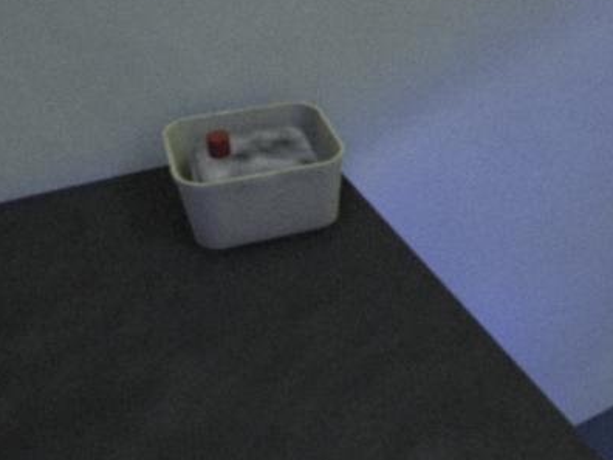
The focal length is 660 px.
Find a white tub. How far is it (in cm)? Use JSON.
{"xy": [304, 205], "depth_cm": 44.1}
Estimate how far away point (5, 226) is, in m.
0.458
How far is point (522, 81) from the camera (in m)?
0.665
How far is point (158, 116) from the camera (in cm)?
49.8
